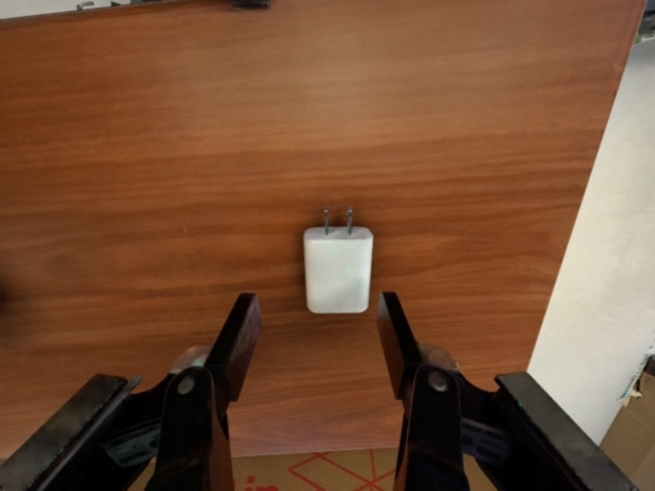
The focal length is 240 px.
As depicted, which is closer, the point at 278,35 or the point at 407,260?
the point at 278,35

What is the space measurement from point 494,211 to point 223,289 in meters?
0.181

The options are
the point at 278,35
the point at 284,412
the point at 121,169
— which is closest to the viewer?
the point at 278,35

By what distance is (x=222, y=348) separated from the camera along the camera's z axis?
0.080m

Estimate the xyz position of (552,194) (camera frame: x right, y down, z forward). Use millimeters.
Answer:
(133, -30, 139)

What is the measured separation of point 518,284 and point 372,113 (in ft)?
0.490

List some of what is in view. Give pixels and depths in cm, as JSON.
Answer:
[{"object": "white charger", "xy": [347, 260], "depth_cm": 12.8}]

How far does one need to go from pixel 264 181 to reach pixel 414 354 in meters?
0.113

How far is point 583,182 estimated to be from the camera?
0.137 m

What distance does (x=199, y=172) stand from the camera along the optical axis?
0.436 feet

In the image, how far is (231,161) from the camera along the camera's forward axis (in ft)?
0.429

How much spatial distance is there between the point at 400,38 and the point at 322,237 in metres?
0.101

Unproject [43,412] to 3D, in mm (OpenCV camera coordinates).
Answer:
(-252, 148, 208)

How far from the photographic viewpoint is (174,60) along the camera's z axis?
4.46 inches

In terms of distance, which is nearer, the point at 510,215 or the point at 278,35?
the point at 278,35

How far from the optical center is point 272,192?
13.7 cm

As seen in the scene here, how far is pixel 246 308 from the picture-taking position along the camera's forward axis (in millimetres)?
97

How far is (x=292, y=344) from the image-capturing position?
0.594 feet
